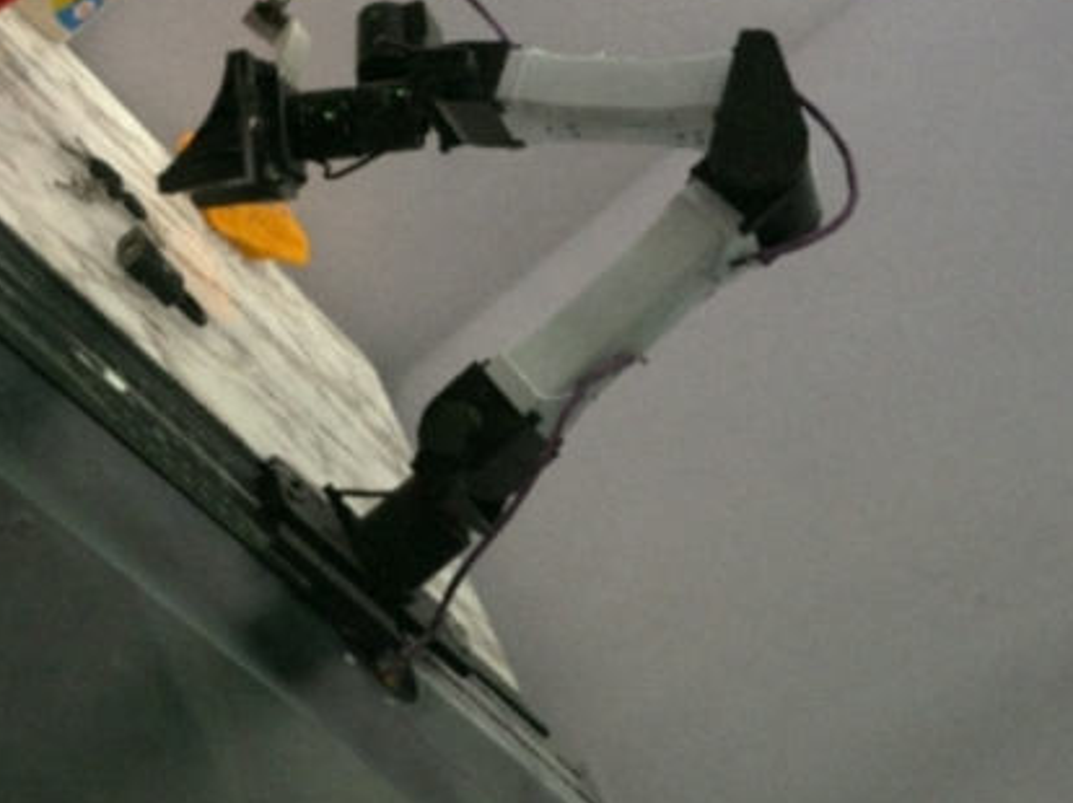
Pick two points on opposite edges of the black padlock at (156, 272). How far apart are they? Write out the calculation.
True size ≈ 9.1 cm
Edges: (121, 238), (207, 323)
Apparent size = √((207 − 121)² + (323 − 238)²) = 121 px
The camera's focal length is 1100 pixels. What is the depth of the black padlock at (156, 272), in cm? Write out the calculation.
Distance = focal length × true size / apparent size = 1100 × 9.1 / 121 = 82.7 cm
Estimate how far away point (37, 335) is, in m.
0.579
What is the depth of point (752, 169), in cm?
69.8
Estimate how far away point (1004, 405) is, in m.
0.904
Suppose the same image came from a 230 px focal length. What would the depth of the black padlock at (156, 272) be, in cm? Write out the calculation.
Distance = focal length × true size / apparent size = 230 × 9.1 / 121 = 17.3 cm
